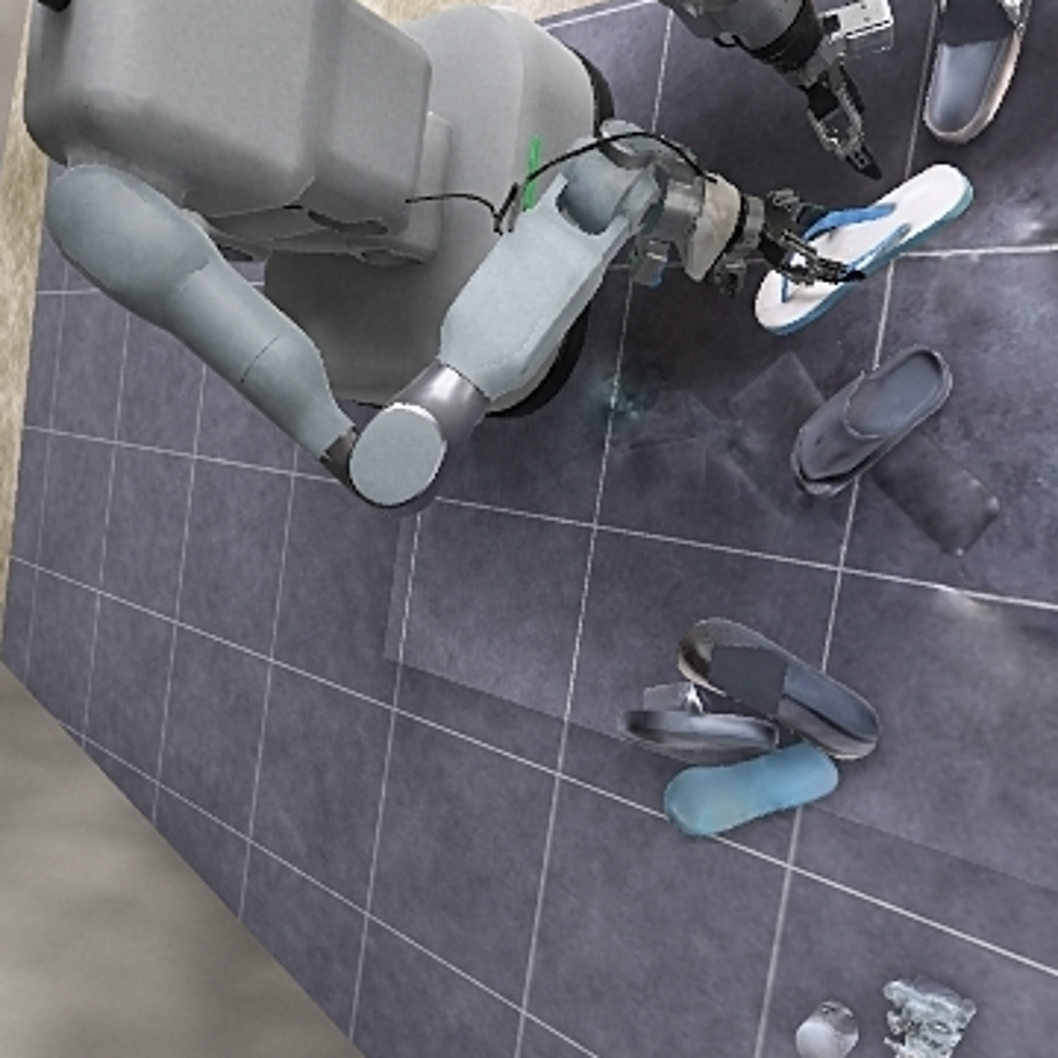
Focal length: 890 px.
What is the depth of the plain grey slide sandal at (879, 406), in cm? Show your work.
True size ≈ 23.3 cm
Opposite edges: (793, 479), (940, 357)
Apparent size = √((940 - 793)² + (479 - 357)²) = 191 px
Distance from the camera = focal length × true size / apparent size = 890 × 23.3 / 191 = 108.6 cm
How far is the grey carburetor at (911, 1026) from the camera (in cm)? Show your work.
True size ≈ 9.7 cm
Opposite edges: (896, 1055), (937, 982)
Apparent size = √((937 - 896)² + (1055 - 982)²) = 84 px
Distance from the camera = focal length × true size / apparent size = 890 × 9.7 / 84 = 102.8 cm
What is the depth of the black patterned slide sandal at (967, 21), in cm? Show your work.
True size ≈ 10.9 cm
Opposite edges: (937, 13), (1022, 36)
Apparent size = √((1022 - 937)² + (36 - 13)²) = 88 px
Distance from the camera = focal length × true size / apparent size = 890 × 10.9 / 88 = 110.2 cm
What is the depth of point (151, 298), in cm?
82.7
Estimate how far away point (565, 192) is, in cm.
88.7
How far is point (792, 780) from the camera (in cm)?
119.9
